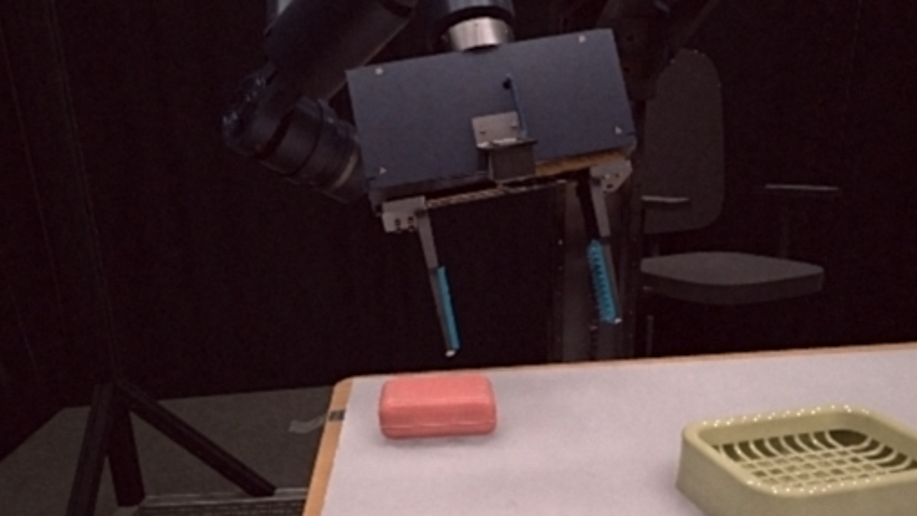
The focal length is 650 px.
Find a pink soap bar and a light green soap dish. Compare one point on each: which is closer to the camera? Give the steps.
Pink soap bar: pixel (468, 408), depth: about 42.2 cm
Light green soap dish: pixel (840, 511), depth: about 29.7 cm
Depths: 29.7 < 42.2
Closer: light green soap dish
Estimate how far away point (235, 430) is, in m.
2.07
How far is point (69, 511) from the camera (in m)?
1.30
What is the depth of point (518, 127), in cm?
37.7
